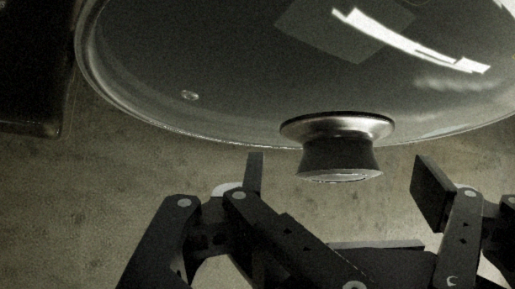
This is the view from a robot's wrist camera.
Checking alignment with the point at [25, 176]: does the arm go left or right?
left
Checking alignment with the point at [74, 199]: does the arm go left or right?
left
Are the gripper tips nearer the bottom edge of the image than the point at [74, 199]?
no
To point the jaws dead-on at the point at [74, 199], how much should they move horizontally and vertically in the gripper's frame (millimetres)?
185 mm to the left; 51 mm down
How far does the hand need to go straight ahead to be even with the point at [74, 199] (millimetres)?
roughly 39 mm
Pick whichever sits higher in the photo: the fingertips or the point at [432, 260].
the fingertips
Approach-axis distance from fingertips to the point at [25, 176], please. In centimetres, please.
roughly 2.8 cm
